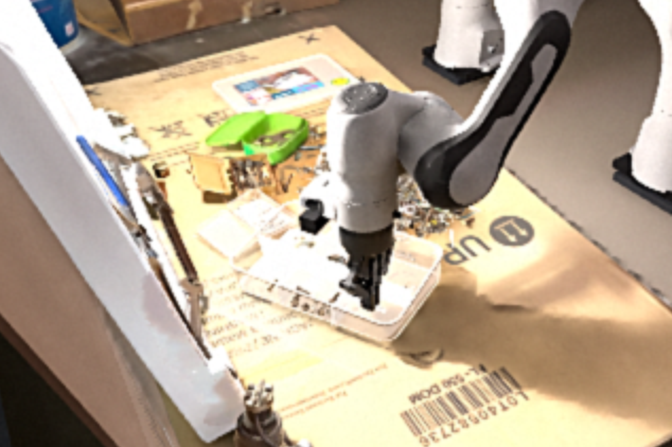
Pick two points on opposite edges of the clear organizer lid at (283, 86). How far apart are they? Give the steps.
True span ≈ 29.4 cm
Opposite edges: (227, 102), (347, 70)
Span in pixels = √((347 − 227)² + (102 − 70)²) = 124 px
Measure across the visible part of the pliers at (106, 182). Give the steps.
True span ≈ 21.1 cm
Opposite edges: (77, 135), (152, 256)
Span in pixels = √((152 − 77)² + (256 − 135)²) = 142 px
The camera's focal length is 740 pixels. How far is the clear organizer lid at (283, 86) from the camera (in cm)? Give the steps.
Depth = focal length × true span / span in pixels = 740 × 29.4 / 124 = 175.5 cm
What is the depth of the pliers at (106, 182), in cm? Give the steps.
Depth = focal length × true span / span in pixels = 740 × 21.1 / 142 = 110.0 cm
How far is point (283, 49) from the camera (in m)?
1.835
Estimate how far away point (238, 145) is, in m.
1.495
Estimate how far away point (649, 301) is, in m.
1.111
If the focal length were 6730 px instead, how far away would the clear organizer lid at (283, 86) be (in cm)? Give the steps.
Depth = focal length × true span / span in pixels = 6730 × 29.4 / 124 = 1595.7 cm
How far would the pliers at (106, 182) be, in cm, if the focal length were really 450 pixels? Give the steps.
Depth = focal length × true span / span in pixels = 450 × 21.1 / 142 = 66.9 cm
